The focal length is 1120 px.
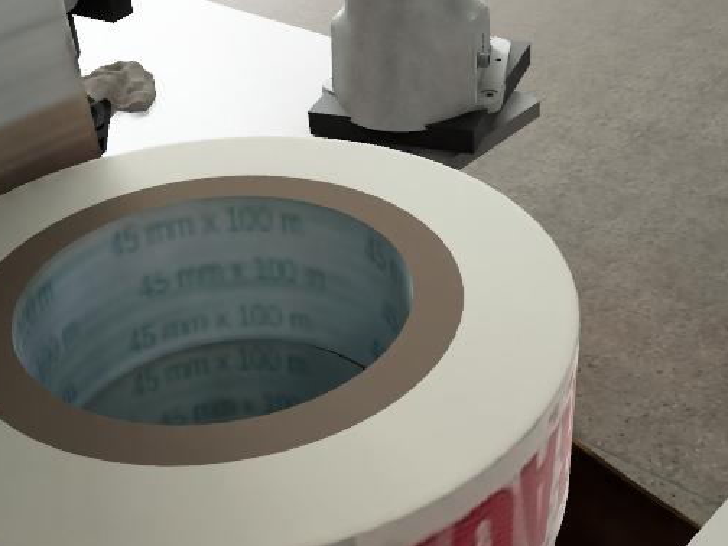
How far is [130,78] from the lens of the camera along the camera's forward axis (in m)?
1.229

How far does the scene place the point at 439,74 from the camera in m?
1.051

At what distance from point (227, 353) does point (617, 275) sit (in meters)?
1.977

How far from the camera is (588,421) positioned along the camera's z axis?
1.850m

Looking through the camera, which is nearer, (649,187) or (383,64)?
(383,64)

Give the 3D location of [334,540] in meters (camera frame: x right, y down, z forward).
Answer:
(-0.004, 0.039, 0.164)

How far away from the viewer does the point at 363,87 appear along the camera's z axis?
1.069m

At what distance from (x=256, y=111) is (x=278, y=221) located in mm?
940

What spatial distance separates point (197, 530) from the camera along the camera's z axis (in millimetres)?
166

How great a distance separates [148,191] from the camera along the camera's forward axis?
10.04 inches

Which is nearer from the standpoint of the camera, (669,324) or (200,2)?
(200,2)

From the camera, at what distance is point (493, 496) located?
180 mm

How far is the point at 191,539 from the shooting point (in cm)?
16.5

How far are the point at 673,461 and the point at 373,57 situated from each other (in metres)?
0.988

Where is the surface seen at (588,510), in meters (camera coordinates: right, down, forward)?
(0.247, 0.262, 1.253)

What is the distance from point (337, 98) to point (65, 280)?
2.954ft

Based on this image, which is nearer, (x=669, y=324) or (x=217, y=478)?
(x=217, y=478)
